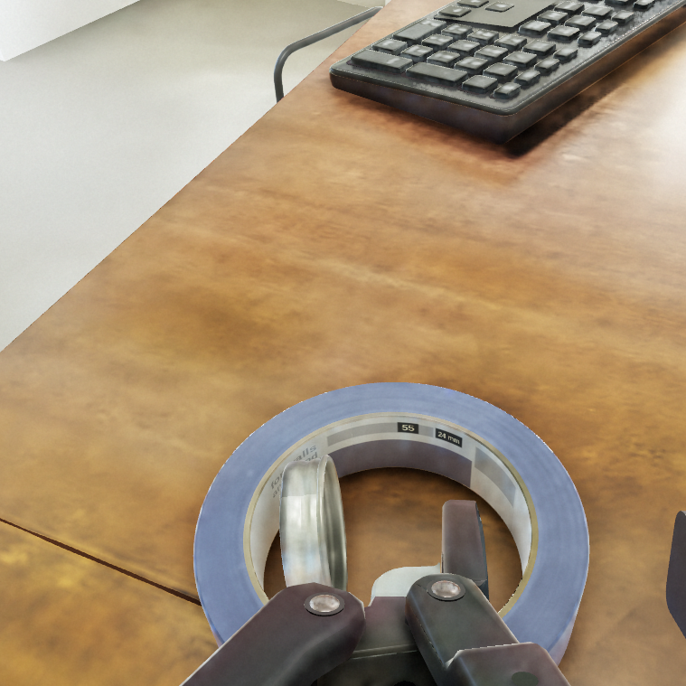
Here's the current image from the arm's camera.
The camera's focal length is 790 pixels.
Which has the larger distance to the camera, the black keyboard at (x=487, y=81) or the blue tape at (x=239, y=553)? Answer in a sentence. The more distant is the black keyboard.
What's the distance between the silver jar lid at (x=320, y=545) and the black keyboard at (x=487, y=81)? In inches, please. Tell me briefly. Just about 11.8 in.
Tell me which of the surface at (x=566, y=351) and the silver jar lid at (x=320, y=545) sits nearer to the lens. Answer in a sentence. The silver jar lid at (x=320, y=545) is closer to the camera.
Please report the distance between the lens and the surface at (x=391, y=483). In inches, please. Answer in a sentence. It's 10.3 in away.
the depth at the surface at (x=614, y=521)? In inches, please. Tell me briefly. Estimated at 9.6 in.
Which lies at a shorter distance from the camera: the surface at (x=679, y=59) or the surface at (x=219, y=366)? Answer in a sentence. The surface at (x=219, y=366) is nearer.
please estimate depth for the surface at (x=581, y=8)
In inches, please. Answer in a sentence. That's 19.4 in.
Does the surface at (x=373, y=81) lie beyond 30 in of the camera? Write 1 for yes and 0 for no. 0
